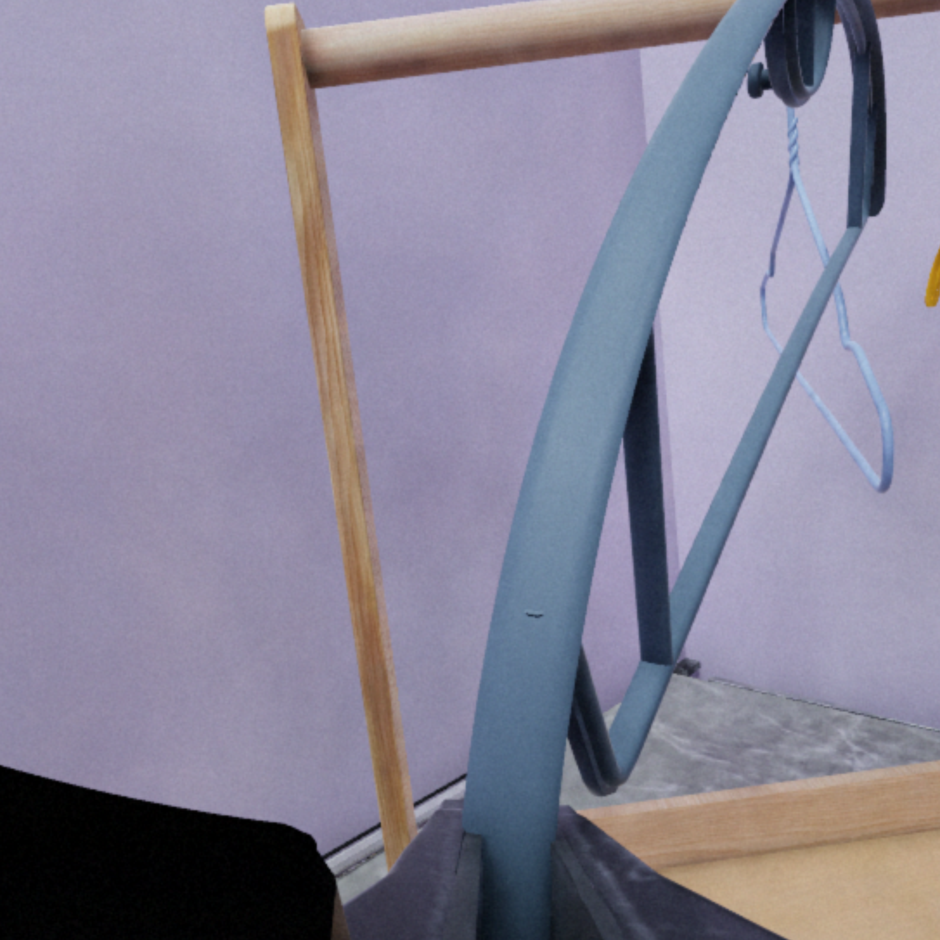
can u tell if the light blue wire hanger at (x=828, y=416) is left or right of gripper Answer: right
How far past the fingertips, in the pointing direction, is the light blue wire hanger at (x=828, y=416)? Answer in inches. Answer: about 11.5 in
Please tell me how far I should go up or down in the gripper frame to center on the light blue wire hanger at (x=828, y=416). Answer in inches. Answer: 3.7 in down
